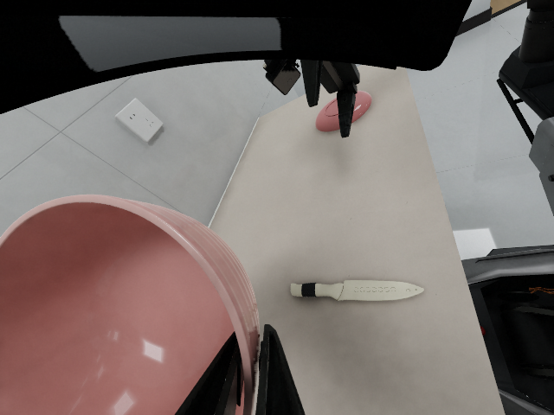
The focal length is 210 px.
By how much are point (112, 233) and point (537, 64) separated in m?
0.63

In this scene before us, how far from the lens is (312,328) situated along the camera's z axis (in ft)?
1.07

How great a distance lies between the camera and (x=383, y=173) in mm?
424

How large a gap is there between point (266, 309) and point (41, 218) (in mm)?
359

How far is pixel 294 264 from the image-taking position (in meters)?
0.41

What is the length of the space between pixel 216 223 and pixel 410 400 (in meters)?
0.57

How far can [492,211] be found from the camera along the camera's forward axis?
965 mm

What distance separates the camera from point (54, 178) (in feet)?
1.32

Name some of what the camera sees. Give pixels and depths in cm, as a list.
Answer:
- white knife [404,291]: 28.6 cm

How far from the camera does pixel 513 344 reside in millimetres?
588

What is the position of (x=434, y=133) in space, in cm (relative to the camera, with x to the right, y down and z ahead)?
(104.7, -49.1, 137.9)

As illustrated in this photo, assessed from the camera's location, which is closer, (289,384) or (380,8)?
(380,8)

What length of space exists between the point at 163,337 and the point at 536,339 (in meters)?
0.90

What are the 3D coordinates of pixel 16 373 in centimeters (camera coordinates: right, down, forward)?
(-14.4, 9.2, 11.5)

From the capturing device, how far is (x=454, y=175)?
1153 millimetres

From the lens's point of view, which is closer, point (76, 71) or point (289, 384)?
point (76, 71)

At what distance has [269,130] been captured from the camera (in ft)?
2.81

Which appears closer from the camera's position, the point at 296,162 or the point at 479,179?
the point at 296,162
